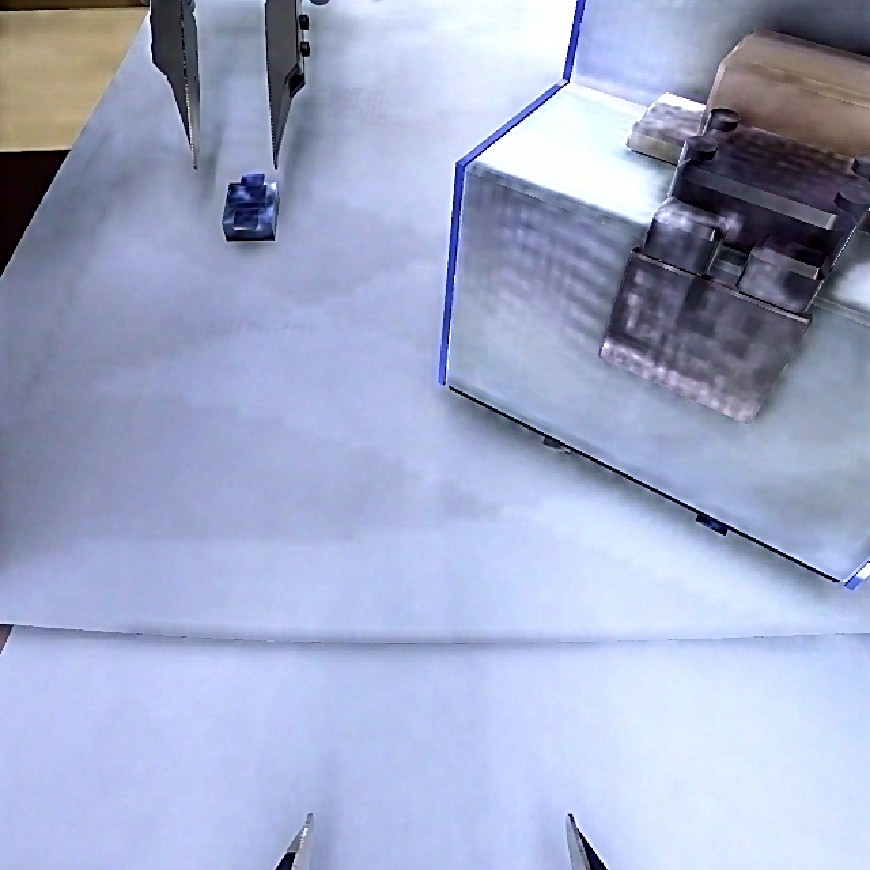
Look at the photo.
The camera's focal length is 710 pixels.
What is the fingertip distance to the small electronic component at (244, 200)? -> Estimated at 23.3 cm.
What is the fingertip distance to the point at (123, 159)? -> Estimated at 30.0 cm.
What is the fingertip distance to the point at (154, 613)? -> Estimated at 10.2 cm.
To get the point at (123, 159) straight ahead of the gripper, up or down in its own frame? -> You'd move up.
